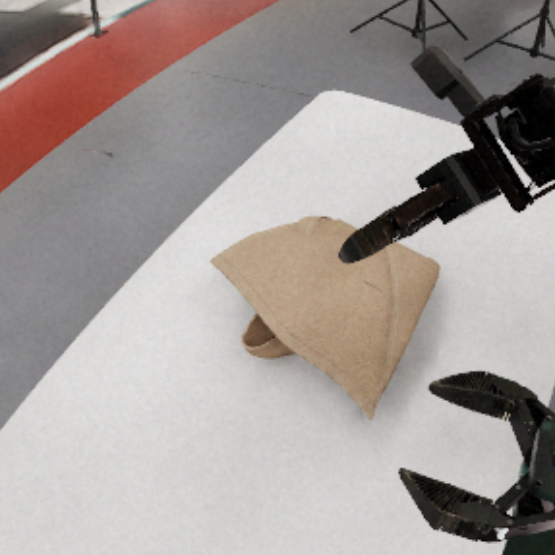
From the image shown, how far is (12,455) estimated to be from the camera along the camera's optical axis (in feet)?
2.239

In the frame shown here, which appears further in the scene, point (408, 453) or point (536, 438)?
point (408, 453)

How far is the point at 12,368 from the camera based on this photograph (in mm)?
1781

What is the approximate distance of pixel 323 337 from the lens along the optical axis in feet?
2.400

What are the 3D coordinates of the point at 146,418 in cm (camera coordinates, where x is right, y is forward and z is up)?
(-16.0, 71.6, -16.4)

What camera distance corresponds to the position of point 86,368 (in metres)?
0.772

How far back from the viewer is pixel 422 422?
0.702m

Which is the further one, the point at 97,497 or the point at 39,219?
the point at 39,219

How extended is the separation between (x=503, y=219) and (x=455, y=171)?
1.575 ft

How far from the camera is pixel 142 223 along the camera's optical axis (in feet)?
7.309

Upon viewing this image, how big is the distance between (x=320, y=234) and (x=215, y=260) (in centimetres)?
15.6

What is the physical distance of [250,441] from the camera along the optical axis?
69.1 cm

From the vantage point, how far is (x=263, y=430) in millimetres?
701

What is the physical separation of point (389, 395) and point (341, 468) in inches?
4.67

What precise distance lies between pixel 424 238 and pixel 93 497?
1.987 feet

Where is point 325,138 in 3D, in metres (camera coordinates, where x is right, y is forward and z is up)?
(0.086, 1.140, 0.262)

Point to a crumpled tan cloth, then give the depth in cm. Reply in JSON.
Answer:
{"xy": [370, 343], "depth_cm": 73.4}

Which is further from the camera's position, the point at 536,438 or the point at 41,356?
the point at 41,356
